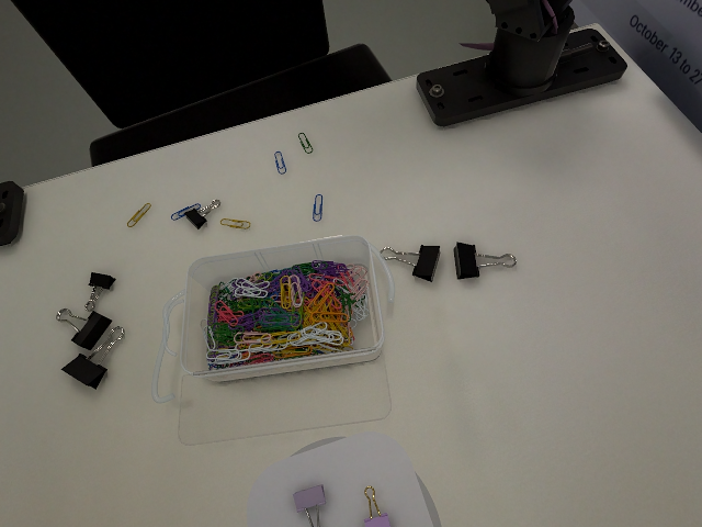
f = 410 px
Q1. How far from the camera would you say the black binder clip at (90, 328) is, in m?
A1. 0.334

Q2. How far from the camera would you say the spot at pixel (438, 317) is, in m?
A2. 0.323

Q3. How far from the camera would you say the spot at pixel (86, 154) is, in m?
A3. 1.522

Q4. How far from the camera would you say the spot at pixel (148, 136) is, in m?
A4. 0.826

Q5. How far from the camera would you say the spot at pixel (287, 100) is, in m?
A5. 0.834

Q6. How far from the camera would you say the spot at pixel (455, 437) is, in m?
A6. 0.283

